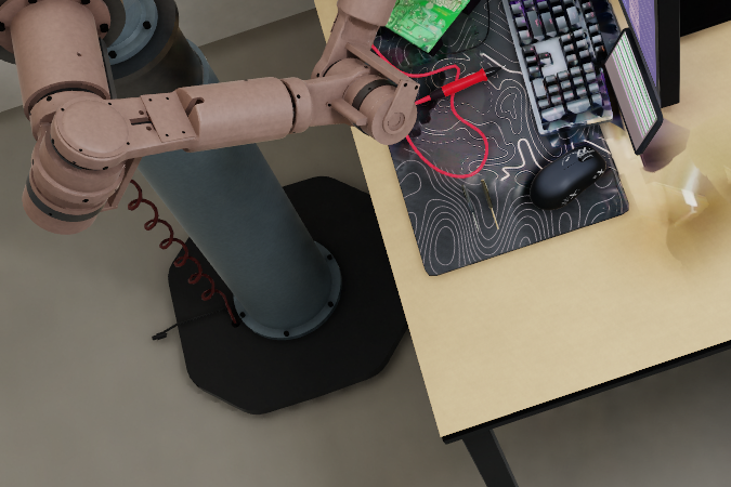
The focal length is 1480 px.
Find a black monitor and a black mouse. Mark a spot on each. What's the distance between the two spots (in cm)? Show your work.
Black monitor: at (657, 8), depth ≈ 187.0 cm
Black mouse: at (565, 184), depth ≈ 205.0 cm
Gap in the image plane ≈ 24.9 cm
Depth gap = 205.0 − 187.0 = 18.0 cm
Total distance = √(gap in the image plane² + depth gap²) = √(24.9² + 18.0²) = 30.7 cm
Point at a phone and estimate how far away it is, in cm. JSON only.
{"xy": [628, 70], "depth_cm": 208.4}
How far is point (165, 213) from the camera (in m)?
2.998
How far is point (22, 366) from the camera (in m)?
2.878
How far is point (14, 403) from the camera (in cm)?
284.5
